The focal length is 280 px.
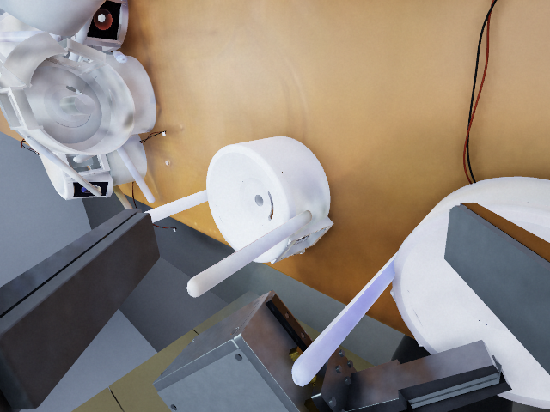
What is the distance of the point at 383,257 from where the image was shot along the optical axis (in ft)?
0.682

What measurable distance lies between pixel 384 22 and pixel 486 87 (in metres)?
0.069

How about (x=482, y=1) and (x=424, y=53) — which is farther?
(x=424, y=53)

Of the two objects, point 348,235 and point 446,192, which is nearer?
point 446,192

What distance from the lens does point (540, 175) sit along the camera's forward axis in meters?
0.133

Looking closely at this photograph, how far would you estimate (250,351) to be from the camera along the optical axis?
0.458 ft

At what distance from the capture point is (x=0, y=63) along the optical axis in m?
0.346

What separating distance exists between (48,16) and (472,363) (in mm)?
391

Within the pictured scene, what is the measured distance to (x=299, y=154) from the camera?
8.44 inches

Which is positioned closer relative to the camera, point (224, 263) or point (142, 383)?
point (224, 263)

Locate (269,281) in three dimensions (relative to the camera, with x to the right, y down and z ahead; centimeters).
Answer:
(-2.6, 42.1, 155.8)

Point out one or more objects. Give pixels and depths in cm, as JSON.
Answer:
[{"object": "white plastic housing", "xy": [284, 175], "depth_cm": 19.3}]

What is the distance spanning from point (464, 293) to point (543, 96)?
102mm

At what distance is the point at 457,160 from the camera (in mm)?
156

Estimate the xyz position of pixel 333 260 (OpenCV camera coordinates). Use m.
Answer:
(0.052, 0.048, 0.243)

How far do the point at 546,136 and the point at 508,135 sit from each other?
1.5cm

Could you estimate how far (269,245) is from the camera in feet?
0.559

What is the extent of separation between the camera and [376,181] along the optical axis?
19.4cm
